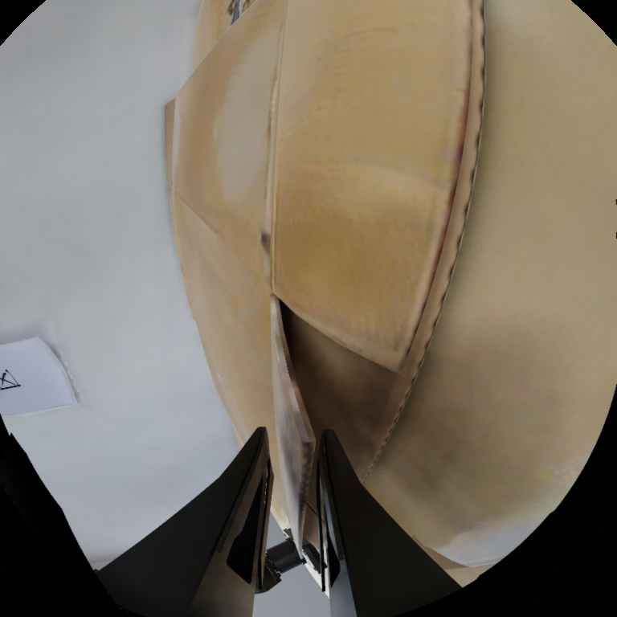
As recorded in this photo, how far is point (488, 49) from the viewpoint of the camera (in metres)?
0.031

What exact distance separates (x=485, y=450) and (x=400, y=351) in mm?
39

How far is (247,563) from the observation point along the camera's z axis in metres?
0.064

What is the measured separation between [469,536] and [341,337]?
98mm

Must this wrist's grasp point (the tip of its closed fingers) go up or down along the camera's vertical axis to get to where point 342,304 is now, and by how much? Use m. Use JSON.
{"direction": "up", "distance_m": 0.052}

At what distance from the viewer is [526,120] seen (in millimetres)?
33

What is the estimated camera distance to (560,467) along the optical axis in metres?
0.040

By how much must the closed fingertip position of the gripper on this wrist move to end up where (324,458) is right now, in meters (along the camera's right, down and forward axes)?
(0.011, -0.005, -0.021)

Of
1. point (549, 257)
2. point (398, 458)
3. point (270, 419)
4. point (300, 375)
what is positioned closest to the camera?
point (549, 257)

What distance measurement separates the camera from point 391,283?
62mm

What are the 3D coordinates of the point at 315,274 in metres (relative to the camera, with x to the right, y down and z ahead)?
(0.002, -0.010, 0.079)

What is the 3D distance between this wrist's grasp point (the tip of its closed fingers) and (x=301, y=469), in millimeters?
33

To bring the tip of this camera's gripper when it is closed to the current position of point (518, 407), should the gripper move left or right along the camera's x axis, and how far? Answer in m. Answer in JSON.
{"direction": "right", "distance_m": 0.055}

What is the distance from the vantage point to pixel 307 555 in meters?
0.346

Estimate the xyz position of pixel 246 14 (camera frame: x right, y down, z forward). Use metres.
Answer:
(-0.027, -0.127, 0.070)

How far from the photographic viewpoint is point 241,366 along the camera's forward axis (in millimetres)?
191

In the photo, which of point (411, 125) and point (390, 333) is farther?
point (390, 333)

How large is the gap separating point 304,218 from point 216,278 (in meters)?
0.124

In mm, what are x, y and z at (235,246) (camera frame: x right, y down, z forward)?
(-35, -30, 130)

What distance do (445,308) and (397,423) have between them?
0.050 metres

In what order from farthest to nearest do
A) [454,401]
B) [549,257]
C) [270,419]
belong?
[270,419] → [454,401] → [549,257]

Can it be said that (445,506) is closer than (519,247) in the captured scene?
No

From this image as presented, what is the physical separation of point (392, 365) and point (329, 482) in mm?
37

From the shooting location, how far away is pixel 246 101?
8.7cm

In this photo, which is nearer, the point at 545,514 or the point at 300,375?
the point at 545,514

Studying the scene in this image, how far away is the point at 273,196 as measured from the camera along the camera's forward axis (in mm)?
86

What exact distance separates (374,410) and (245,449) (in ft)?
0.150
